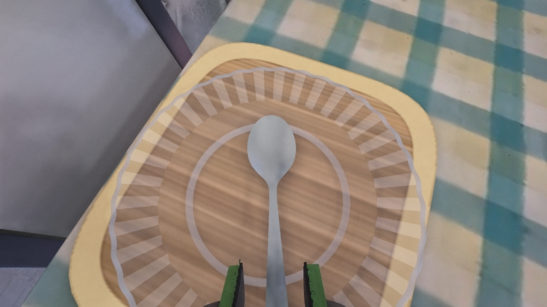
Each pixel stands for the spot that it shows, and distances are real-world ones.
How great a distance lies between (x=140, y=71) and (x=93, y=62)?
2.20 inches

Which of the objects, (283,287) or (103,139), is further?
(103,139)

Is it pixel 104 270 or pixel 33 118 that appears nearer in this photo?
pixel 104 270

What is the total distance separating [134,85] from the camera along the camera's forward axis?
0.974ft

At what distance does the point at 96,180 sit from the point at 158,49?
17.6 cm

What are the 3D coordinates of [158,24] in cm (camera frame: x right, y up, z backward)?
(-14.6, 16.3, -31.3)

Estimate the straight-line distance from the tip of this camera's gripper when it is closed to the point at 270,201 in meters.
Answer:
0.051

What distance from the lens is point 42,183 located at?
0.236 metres

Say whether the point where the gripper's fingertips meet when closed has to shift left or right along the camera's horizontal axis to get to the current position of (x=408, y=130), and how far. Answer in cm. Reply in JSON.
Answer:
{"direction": "right", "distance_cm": 12.1}

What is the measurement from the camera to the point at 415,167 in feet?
0.688

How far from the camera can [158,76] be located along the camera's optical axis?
0.326 m

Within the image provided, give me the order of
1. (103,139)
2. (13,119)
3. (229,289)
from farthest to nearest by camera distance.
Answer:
(103,139)
(13,119)
(229,289)

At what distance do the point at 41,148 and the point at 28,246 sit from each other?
0.106 meters

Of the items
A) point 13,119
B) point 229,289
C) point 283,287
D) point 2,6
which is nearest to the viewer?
point 229,289

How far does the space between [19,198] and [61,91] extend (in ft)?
0.339

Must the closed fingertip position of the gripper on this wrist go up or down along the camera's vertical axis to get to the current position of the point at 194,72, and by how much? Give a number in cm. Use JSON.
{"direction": "up", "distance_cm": 15.5}

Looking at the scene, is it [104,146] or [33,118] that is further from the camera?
[104,146]

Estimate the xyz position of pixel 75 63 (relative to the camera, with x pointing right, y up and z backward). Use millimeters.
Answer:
(-186, 84, -232)

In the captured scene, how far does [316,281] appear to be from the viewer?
0.127 meters

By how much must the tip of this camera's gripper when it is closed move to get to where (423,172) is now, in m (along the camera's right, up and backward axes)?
(0.125, 0.057, -0.062)

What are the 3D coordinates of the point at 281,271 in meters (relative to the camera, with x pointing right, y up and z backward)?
(0.005, -0.078, -0.162)

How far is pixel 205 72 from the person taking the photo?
250 mm

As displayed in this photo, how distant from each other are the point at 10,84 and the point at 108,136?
97mm

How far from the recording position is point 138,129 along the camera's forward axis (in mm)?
321

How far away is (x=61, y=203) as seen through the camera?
0.843 feet

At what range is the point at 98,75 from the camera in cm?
25.4

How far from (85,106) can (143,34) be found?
0.105 meters
